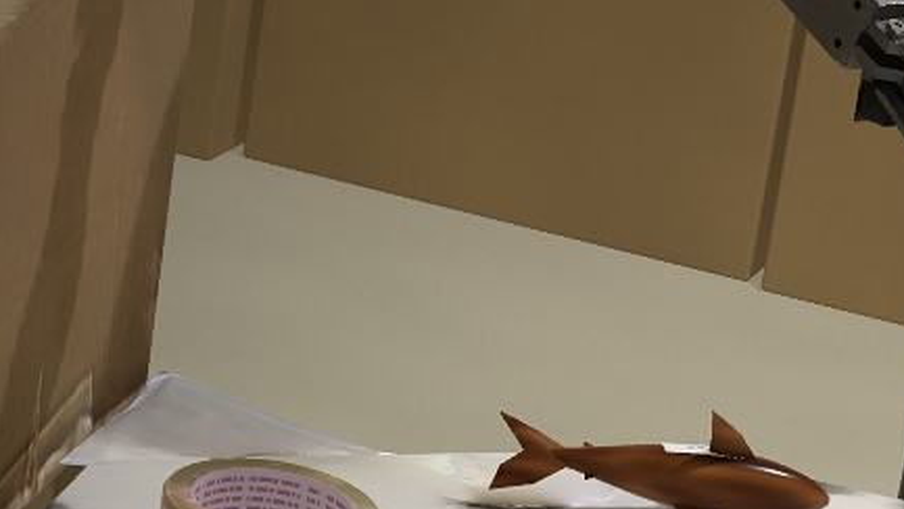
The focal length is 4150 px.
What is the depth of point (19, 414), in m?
2.055
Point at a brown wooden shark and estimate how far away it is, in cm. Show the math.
Position in the image: (700, 470)
Edge pixels: (496, 473), (799, 473)
Apparent span = 799 − 496 = 303 px
Actual span ≈ 16.6 cm
Depth = focal length × actual span / apparent span = 4150 × 16.6 / 303 = 227.4 cm
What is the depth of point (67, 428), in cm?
215.3
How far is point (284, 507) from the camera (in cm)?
202.4
